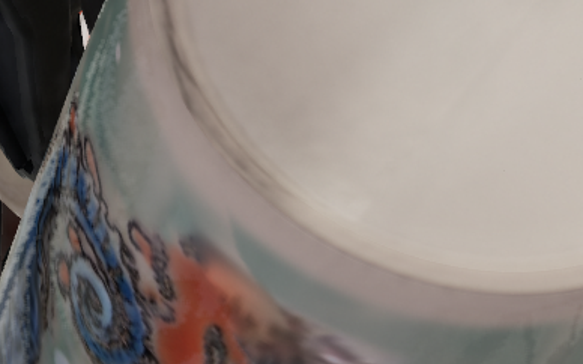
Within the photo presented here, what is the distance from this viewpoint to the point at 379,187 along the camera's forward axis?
0.219 meters

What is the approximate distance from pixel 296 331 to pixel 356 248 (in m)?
0.016

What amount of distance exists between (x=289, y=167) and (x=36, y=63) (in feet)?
0.268

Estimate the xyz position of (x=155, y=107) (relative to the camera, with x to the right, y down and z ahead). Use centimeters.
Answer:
(-1.4, -0.8, 22.2)

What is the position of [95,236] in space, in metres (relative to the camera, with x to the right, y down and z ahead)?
(-0.023, 0.006, 0.243)

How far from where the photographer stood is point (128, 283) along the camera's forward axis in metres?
0.239

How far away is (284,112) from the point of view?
0.221m

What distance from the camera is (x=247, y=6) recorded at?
0.227 m

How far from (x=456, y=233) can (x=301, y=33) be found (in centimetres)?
2.8

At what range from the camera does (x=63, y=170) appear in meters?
0.253

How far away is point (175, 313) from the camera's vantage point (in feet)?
0.770

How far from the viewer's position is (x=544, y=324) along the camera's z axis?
0.722ft

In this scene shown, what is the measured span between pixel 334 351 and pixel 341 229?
0.056 feet

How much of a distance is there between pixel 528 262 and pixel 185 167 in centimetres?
3.7

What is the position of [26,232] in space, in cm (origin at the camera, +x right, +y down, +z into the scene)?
(-3.5, 0.7, 27.6)

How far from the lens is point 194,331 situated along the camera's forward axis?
0.768 ft

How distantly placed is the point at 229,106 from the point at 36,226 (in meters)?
0.057

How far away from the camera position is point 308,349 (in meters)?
0.226
